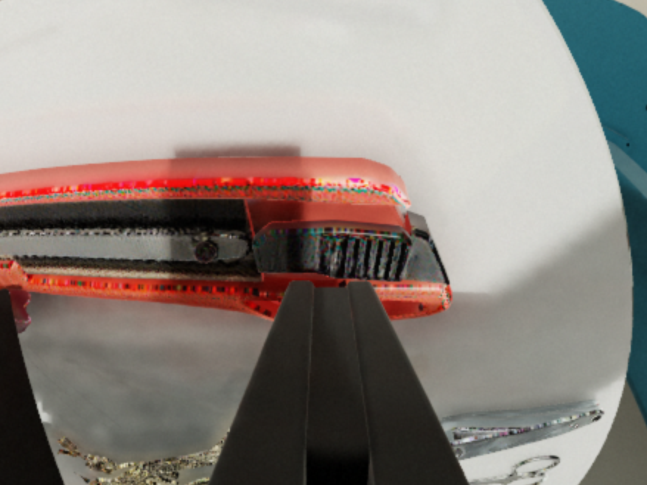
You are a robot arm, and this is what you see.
Depth-wise, the large red utility knife at x=92, y=229 or point x=90, y=431: which comes first?
Answer:
large red utility knife at x=92, y=229
6.4 centimetres: is point x=64, y=304 farther than that from the camera? Write 1 for yes and 0 for no.
Answer:
1
Can you estimate how far point x=218, y=328 is from point x=64, y=304? Measure in cm. Digits only.
Answer:
5.1
Determine whether point x=218, y=328 or point x=333, y=5 is closer to the camera.
Answer:
point x=333, y=5
I'd like the distance from the camera to point x=560, y=143. Measure in cm. Digits only.
Answer:
9.0
Give me the range from the camera to point x=142, y=185. Measure in cm. Digits only.
Answer:
8.4
